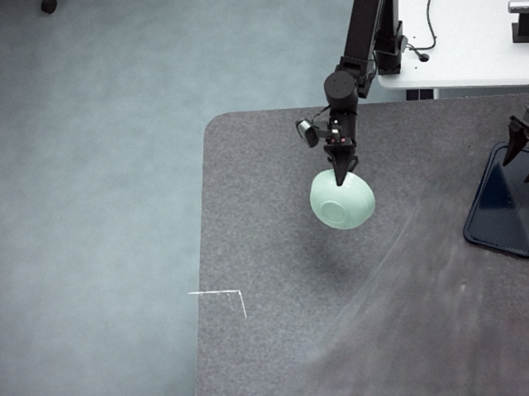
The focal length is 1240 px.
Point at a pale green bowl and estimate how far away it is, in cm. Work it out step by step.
Position in the image: (345, 201)
Opposite edges: (317, 175), (363, 221)
Size in pixels = √((363 - 317)² + (221 - 175)²) = 65 px
Actual size ≈ 13.2 cm
Distance from the camera = focal length · actual size / size in pixels = 1240 · 13.2 / 65 = 251.8 cm
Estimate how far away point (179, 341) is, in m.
3.414
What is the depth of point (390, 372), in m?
2.471
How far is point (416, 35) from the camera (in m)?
2.936
